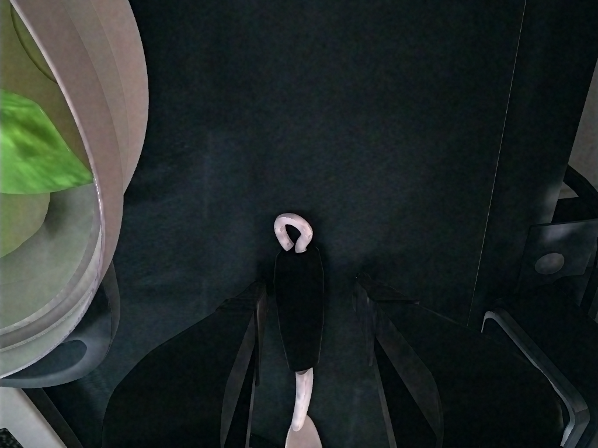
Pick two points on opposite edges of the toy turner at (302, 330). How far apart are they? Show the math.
True span: about 1.6 cm
Endpoints: (279, 330), (322, 330)
Span in pixels = 322 - 279 = 43 px
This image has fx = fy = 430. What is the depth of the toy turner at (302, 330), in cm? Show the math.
Distance from the camera = focal length * true span / span in pixels = 430 * 1.6 / 43 = 16.0 cm
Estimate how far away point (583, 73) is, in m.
0.11
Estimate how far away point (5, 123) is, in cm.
7.4
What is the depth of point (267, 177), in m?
0.13
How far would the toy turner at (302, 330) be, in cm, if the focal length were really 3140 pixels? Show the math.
Distance from the camera = focal length * true span / span in pixels = 3140 * 1.6 / 43 = 116.8 cm
